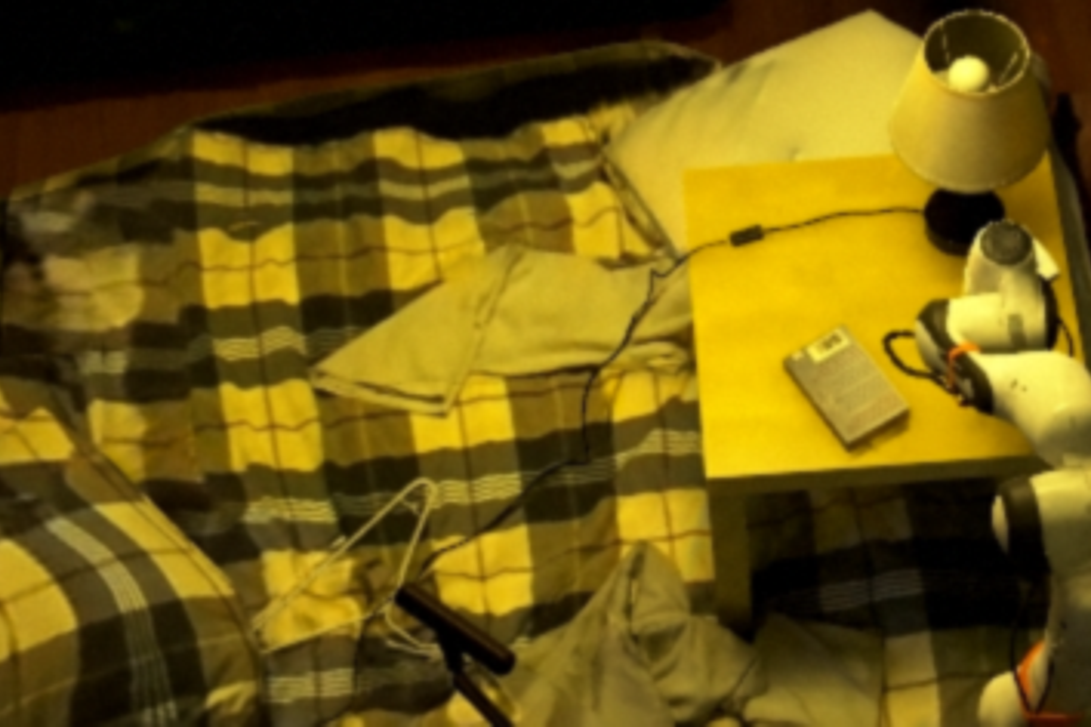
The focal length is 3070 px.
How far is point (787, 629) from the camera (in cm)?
454.8
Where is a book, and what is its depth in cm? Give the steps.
Position in the image: (852, 411)
Opposite edges: (817, 410), (878, 364)
Apparent span = sqrt((878 - 817)^2 + (410 - 364)^2) = 76 px
Physical span: about 11.2 cm
Depth = focal length * physical span / apparent span = 3070 * 11.2 / 76 = 452.4 cm
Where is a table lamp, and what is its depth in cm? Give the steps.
Position in the image: (941, 152)
Opposite edges: (897, 154), (1045, 111)
Apparent span = sqrt((1045 - 897)^2 + (154 - 111)^2) = 154 px
Physical span: about 21.5 cm
Depth = focal length * physical span / apparent span = 3070 * 21.5 / 154 = 428.6 cm
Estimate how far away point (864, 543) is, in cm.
461.2
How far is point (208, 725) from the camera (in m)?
4.479
